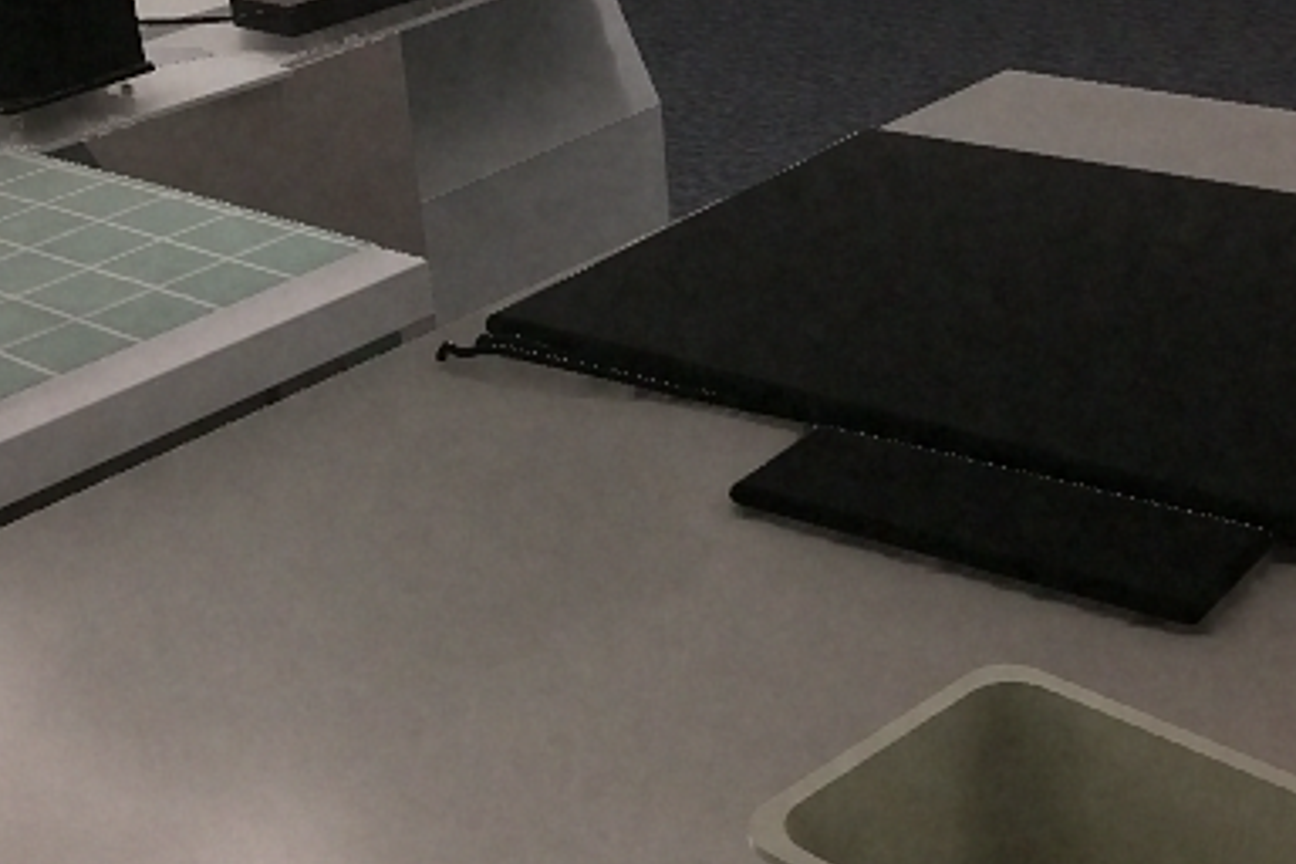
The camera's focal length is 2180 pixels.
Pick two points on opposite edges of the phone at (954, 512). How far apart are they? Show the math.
Actual size ≈ 16.8 cm
Edge pixels: (756, 465), (1239, 580)
Size in pixels = √((1239 − 756)² + (580 − 465)²) = 497 px
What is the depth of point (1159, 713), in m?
0.606
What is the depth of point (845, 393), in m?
0.788
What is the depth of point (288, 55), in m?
1.433
